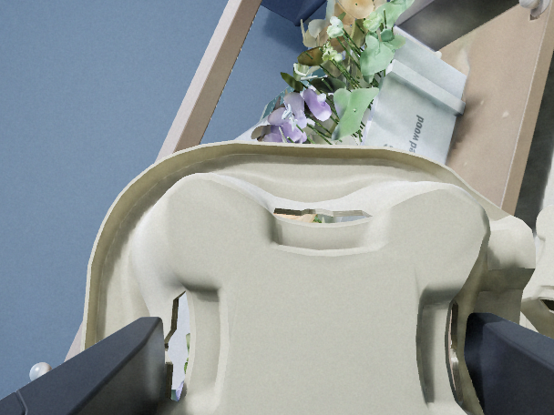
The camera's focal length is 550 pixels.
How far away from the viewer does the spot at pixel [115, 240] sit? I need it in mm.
Approximately 143 millimetres

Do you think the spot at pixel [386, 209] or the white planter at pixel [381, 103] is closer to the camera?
The spot at pixel [386, 209]

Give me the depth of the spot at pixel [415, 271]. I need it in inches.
Approximately 3.8 inches

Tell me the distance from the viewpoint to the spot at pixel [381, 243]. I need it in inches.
Approximately 3.9 inches

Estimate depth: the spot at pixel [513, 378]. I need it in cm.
Approximately 8.9 centimetres

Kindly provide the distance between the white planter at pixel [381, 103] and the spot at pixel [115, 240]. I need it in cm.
Approximately 32.0 centimetres

